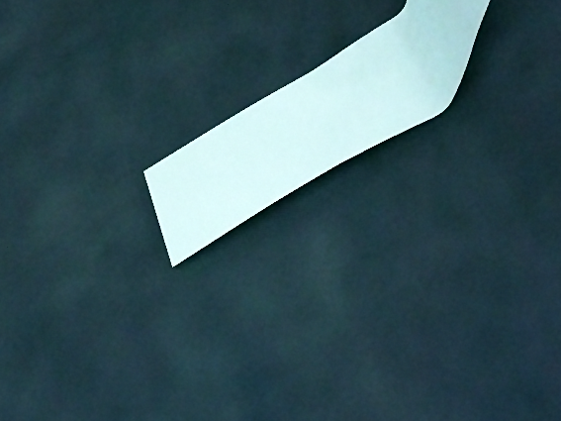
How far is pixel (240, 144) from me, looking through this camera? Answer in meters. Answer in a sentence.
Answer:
The distance between the camera and pixel (240, 144) comes out to 0.437m.
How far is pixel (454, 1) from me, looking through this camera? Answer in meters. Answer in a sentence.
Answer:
The distance between the camera and pixel (454, 1) comes out to 0.410m.
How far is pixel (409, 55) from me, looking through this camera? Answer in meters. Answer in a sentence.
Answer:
The distance between the camera and pixel (409, 55) comes out to 0.427m.
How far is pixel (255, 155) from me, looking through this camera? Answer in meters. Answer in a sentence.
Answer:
The distance between the camera and pixel (255, 155) comes out to 0.434m.
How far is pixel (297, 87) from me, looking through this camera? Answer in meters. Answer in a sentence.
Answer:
The distance between the camera and pixel (297, 87) comes out to 0.436m.
